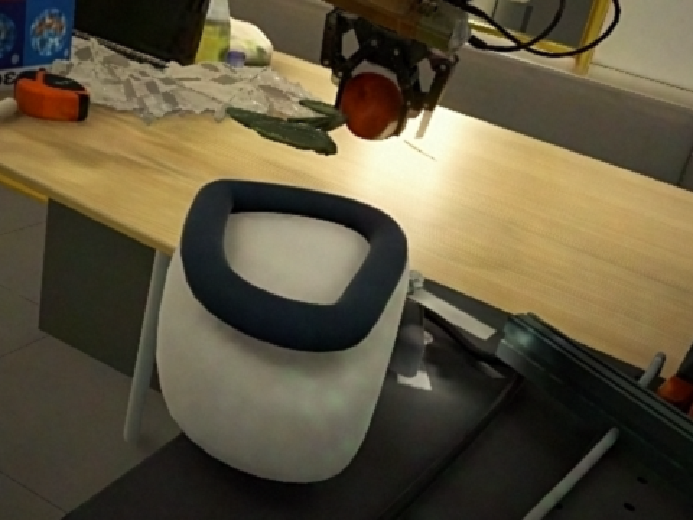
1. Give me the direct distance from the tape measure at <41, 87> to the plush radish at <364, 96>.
38.5 cm
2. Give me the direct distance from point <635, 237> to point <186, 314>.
85.6 cm
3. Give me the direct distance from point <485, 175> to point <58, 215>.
151.3 cm
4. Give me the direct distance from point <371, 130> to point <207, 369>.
58.9 cm
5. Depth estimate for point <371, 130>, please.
86.3 cm
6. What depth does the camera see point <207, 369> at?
30.6 cm
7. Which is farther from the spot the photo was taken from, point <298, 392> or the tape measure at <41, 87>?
the tape measure at <41, 87>
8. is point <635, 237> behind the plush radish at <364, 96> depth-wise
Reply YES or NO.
YES
